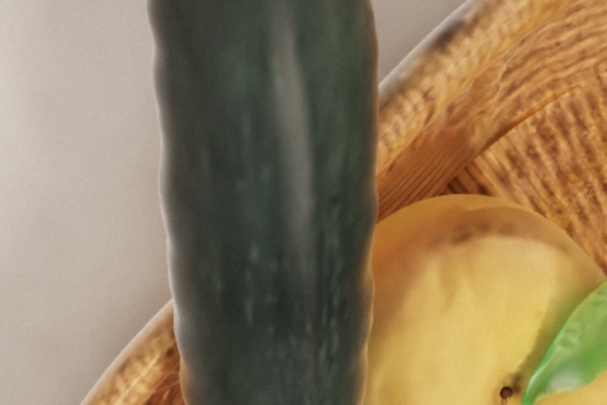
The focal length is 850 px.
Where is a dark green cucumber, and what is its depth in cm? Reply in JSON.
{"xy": [293, 135], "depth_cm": 11.9}
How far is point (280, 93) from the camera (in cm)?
11.6
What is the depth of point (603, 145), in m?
0.246
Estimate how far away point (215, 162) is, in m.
0.122
